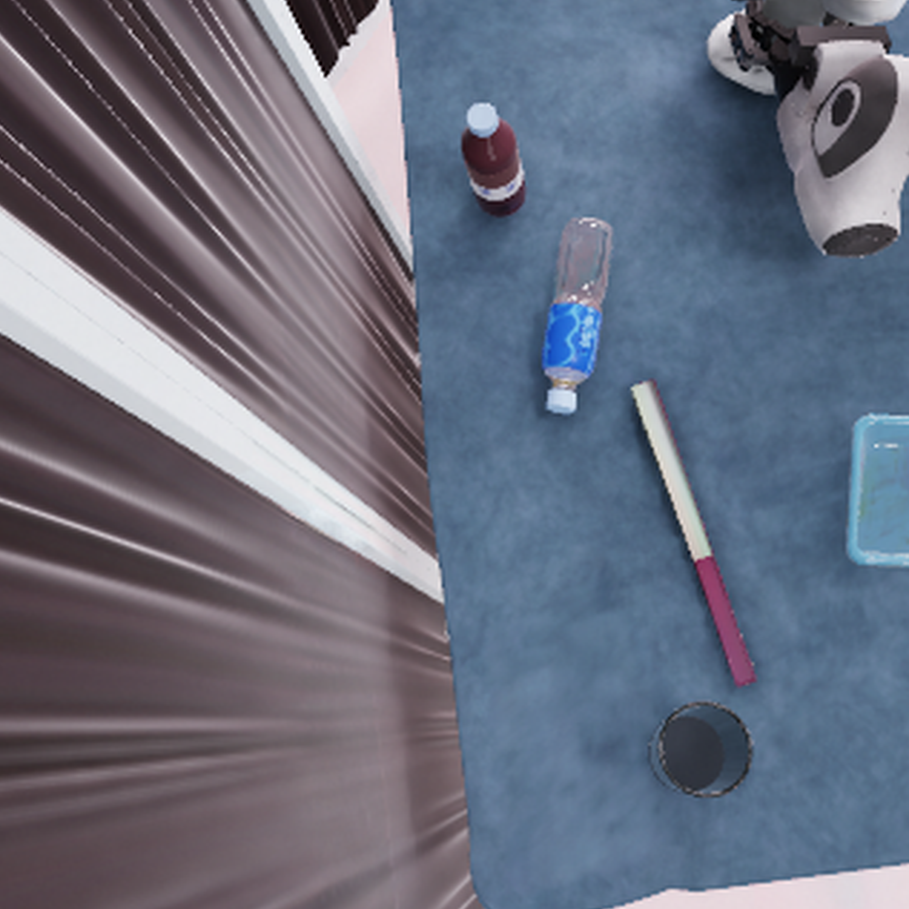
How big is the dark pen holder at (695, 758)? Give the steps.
Real size ~ 9.0 cm
Edges: (668, 786), (738, 716)
Size in the image = sqrt((738 - 668)**2 + (786 - 716)**2) = 99 px
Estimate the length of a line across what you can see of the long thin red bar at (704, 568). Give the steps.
Real size ~ 32.3 cm
Edges: (642, 384), (744, 684)
Size in the image = sqrt((744 - 642)**2 + (684 - 384)**2) = 317 px
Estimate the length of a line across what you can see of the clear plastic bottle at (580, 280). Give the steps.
Real size ~ 18.8 cm
Edges: (563, 389), (590, 217)
Size in the image = sqrt((590 - 563)**2 + (389 - 217)**2) = 174 px
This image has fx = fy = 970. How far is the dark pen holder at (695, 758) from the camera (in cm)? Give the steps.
Distance = focal length * real size / size in the image = 970 * 9.0 / 99 = 88.2 cm
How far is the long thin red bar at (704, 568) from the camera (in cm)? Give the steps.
Distance = focal length * real size / size in the image = 970 * 32.3 / 317 = 98.8 cm
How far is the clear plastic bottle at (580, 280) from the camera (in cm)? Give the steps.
Distance = focal length * real size / size in the image = 970 * 18.8 / 174 = 104.8 cm
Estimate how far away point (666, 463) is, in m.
1.011
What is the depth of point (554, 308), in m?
1.030
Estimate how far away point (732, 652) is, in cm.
97.4
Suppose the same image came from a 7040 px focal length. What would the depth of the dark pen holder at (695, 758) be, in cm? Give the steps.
Distance = focal length * real size / size in the image = 7040 * 9.0 / 99 = 640.0 cm
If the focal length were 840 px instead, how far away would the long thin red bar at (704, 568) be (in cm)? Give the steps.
Distance = focal length * real size / size in the image = 840 * 32.3 / 317 = 85.6 cm
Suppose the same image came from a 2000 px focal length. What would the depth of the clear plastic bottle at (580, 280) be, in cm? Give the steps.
Distance = focal length * real size / size in the image = 2000 * 18.8 / 174 = 216.1 cm
